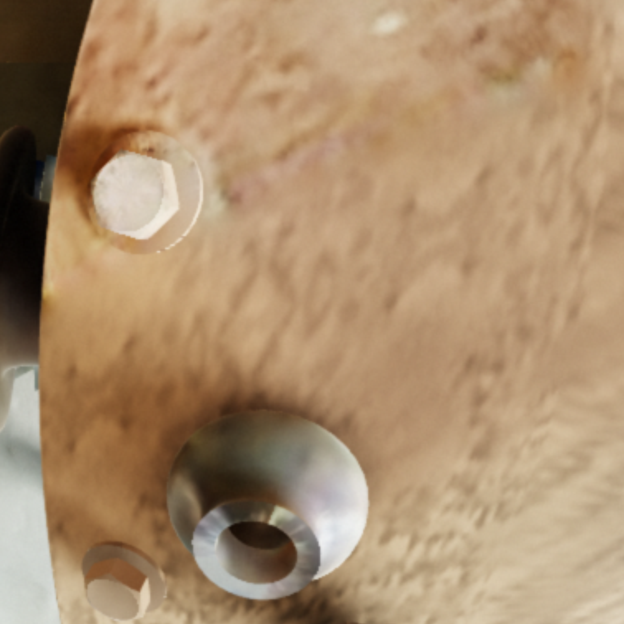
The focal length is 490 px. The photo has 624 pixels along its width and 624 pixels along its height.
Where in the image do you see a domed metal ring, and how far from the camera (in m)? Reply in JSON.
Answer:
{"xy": [284, 489], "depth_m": 0.084}

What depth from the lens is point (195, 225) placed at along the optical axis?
3.66 inches

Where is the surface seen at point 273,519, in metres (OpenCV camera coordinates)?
(-0.007, 0.035, 0.078)

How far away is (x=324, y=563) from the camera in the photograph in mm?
89

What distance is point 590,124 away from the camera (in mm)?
87

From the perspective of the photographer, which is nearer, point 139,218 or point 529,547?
point 139,218

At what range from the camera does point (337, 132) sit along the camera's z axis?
0.292 feet

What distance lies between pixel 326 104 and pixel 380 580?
0.108 metres

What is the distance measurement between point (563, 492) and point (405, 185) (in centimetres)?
8.2

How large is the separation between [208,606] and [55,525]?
0.148 ft

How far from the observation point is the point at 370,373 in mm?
97

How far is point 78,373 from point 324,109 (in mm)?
76

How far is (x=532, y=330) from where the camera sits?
9.5cm

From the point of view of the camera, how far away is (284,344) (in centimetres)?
9.7

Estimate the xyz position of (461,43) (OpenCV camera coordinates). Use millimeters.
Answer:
(30, -54, 85)

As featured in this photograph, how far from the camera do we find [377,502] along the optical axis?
4.04 inches

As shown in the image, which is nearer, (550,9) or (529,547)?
(550,9)
